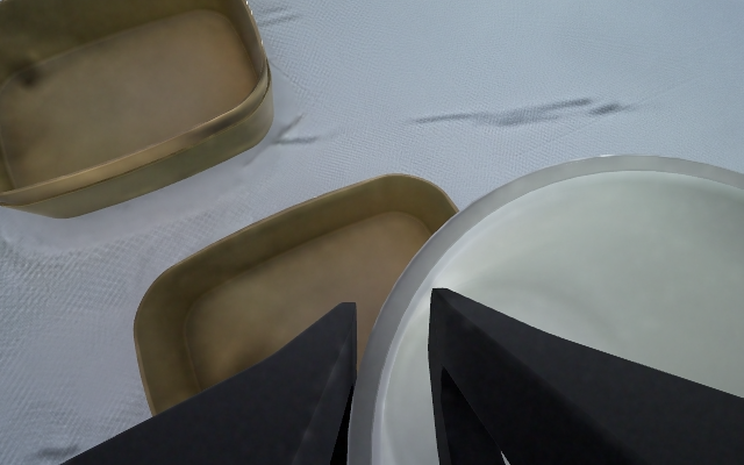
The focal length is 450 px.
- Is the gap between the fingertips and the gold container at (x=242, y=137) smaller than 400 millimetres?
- yes
